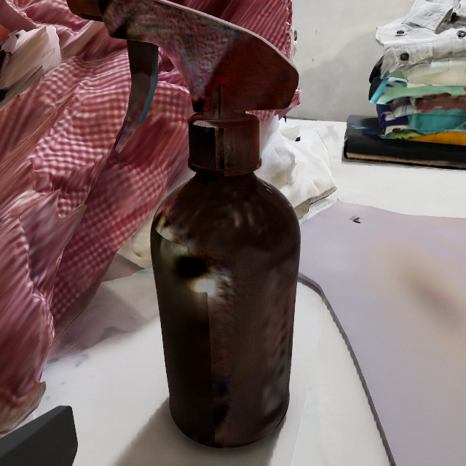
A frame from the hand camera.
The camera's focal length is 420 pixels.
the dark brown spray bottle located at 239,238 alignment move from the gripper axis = 15 millimeters left and 23 millimeters up
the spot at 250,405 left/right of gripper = left
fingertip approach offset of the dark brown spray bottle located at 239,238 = 77 millimeters
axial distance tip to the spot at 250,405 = 87 millimeters
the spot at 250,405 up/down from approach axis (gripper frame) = 70 millimeters down
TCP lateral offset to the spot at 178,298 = 43 millimeters left
